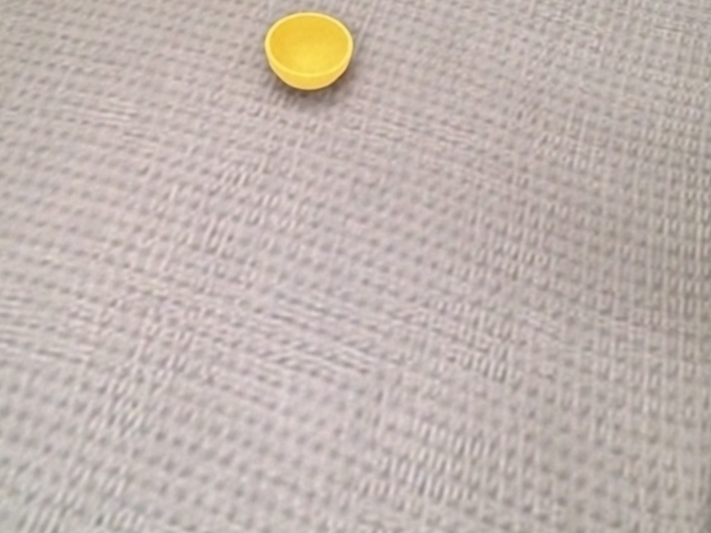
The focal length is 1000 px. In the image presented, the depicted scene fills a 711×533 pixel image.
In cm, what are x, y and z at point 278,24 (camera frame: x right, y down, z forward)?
(-4.4, -13.7, 56.2)

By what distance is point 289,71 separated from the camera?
1.785ft

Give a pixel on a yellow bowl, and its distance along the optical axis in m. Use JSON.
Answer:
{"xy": [297, 59], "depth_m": 0.573}

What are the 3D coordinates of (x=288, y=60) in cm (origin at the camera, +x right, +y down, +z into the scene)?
(-3.9, -11.8, 57.2)

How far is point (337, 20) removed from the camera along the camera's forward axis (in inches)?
22.29

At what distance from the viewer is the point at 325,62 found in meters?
0.573

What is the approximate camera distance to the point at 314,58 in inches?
22.62

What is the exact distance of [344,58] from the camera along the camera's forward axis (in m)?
0.551

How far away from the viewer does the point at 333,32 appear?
570 millimetres

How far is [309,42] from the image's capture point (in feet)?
1.894

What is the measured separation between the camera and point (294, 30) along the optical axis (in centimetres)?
57.3
